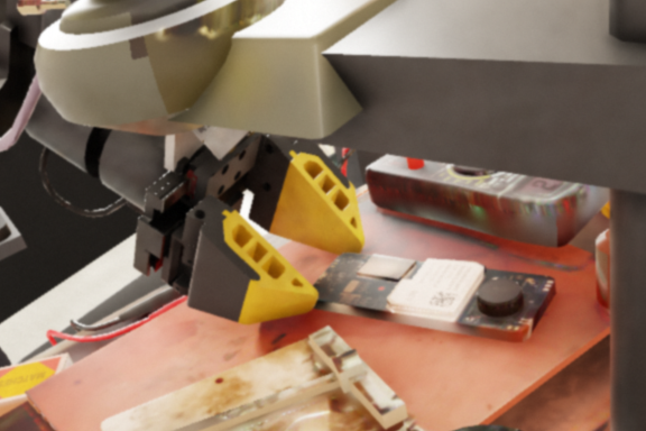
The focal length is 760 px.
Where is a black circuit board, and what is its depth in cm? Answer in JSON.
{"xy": [468, 300], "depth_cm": 36.8}
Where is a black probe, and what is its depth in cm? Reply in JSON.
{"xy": [135, 311], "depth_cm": 48.4}
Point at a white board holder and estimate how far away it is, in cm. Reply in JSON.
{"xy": [306, 383], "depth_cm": 34.4}
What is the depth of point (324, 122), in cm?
22.7
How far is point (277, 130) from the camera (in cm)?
23.7
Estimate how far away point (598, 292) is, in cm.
34.9
